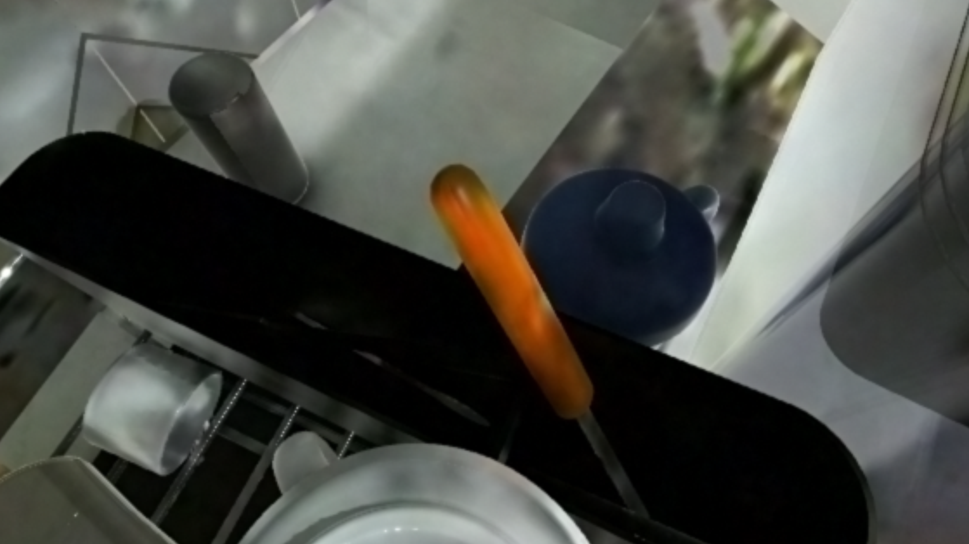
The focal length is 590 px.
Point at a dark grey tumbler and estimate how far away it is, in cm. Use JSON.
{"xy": [252, 136], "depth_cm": 33.2}
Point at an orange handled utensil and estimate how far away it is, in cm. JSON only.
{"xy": [517, 309], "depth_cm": 16.6}
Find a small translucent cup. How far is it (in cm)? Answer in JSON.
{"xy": [146, 390], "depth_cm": 24.4}
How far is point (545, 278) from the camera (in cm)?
23.5
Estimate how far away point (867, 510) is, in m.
0.155
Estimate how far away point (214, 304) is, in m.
0.307
